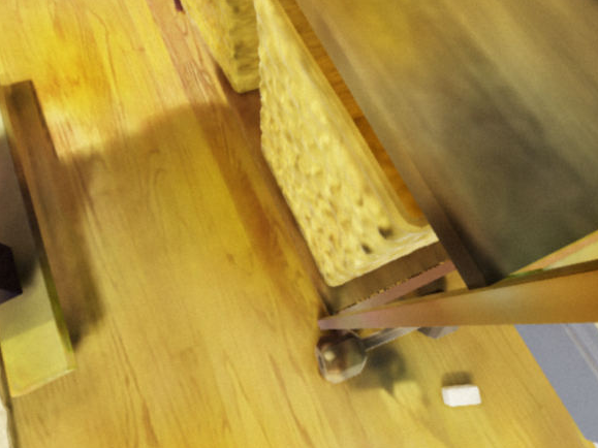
Which object has the greater depth, the dumbbell seen at <348, 352> or the surface at <439, 32>?
the dumbbell seen at <348, 352>
Less than 250 millimeters from the camera: is that where the small white block seen at <466, 392> is?
no
Estimate the camera's range to the surface at <289, 85>. (Unit: millimetres)
roughly 318 millimeters
Could you estimate how far the surface at <221, 104> is from the camera? (Unit: millimetres)
roughly 714 millimeters
camera to the surface at <476, 372> distance pls
(Unit: millimetres)
roughly 575 millimeters
how far away is the surface at <471, 36> from the camera in this shot
(Unit: millimetres)
roughly 202 millimeters
